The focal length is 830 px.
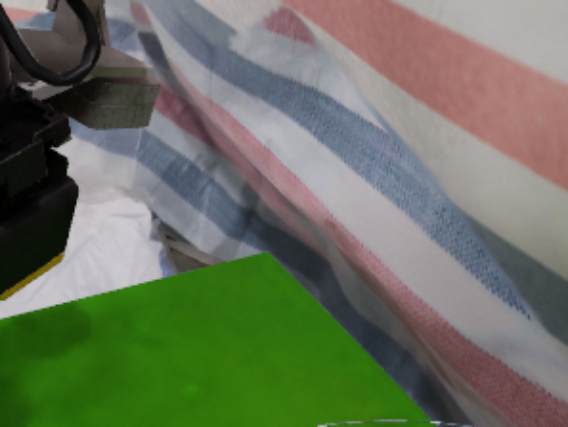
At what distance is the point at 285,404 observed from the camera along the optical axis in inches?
23.10

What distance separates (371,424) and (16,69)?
36.2 centimetres

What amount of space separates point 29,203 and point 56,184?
16 mm

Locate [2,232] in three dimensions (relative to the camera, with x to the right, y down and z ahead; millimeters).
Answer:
(-114, 8, 335)

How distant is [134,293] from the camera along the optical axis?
65.0cm

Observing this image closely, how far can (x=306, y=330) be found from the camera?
0.66 m

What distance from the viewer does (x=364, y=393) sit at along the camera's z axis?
61.2 centimetres

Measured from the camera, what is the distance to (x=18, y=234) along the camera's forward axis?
34.2 centimetres

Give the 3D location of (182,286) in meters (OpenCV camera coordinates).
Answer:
(-0.081, 0.058, 0.669)

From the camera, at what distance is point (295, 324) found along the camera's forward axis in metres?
0.66

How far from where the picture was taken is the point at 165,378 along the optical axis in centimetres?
58.4

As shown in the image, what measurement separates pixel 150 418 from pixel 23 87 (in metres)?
0.28

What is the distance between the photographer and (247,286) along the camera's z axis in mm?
685

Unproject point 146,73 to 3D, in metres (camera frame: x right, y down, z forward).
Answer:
(-0.064, -0.065, 0.383)

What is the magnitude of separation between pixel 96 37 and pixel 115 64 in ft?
0.15

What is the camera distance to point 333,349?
25.32 inches
